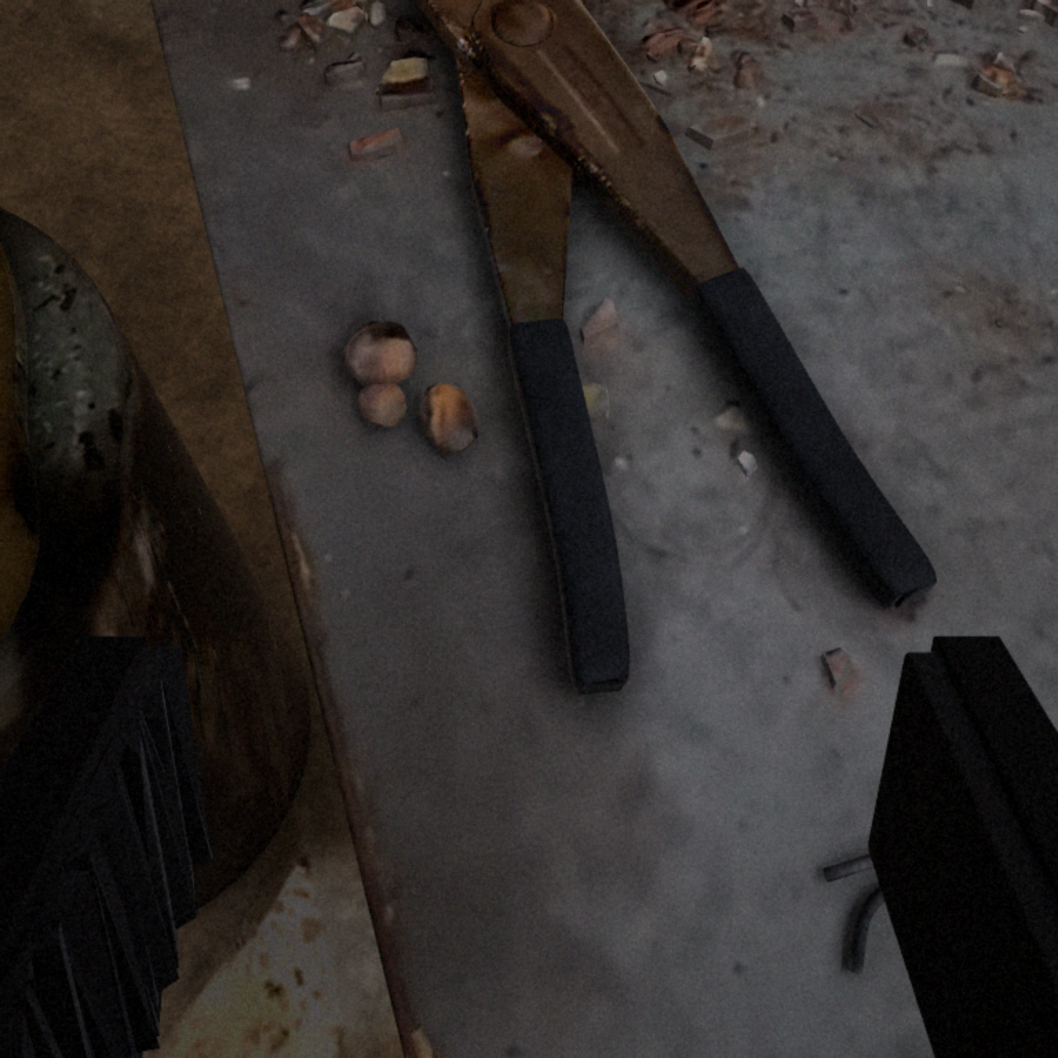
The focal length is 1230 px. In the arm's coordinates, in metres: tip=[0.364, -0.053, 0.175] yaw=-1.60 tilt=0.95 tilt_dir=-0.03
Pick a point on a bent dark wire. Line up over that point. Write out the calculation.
Bent dark wire: at (857, 966)
Where the gripper would land: (536, 886)
Gap right in the image ~ 0.055 m
Gap up in the image ~ -0.014 m
Image right, in the arm's axes = (cos(yaw), sin(yaw)) = (cos(-1.60), sin(-1.60)) = (-0.029, -1.000)
Image up, in the arm's axes = (-sin(yaw), cos(yaw)) = (1.000, -0.029)
Move = gap right * image right + gap up * image up = 0.055 * (-0.029, -1.000) + (-0.014) * (1.000, -0.029) = (-0.016, -0.055) m
Goal = tip + move = (0.364, -0.053) + (-0.016, -0.055) = (0.348, -0.108) m
Distance to move = sqrt((-0.016)**2 + (-0.055)**2) = 0.057 m
Lined up before moving (within 0.02 m)? 0.057 >= 0.02, so no
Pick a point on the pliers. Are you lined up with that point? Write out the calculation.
Pliers: at (573, 98)
Where the gripper would land: (536, 886)
Gap right in the image ~ 0.009 m
Gap up in the image ~ 0.169 m
Image right, in the arm's axes = (cos(yaw), sin(yaw)) = (cos(-1.60), sin(-1.60)) = (-0.029, -1.000)
Image up, in the arm's axes = (-sin(yaw), cos(yaw)) = (1.000, -0.029)
Move = gap right * image right + gap up * image up = 0.009 * (-0.029, -1.000) + 0.169 * (1.000, -0.029) = (0.169, -0.014) m
Goal = tip + move = (0.364, -0.053) + (0.169, -0.014) = (0.533, -0.067) m
Distance to move = sqrt(0.169**2 + (-0.014)**2) = 0.170 m
Lined up (within 0.02 m)? 0.170 >= 0.02, so no
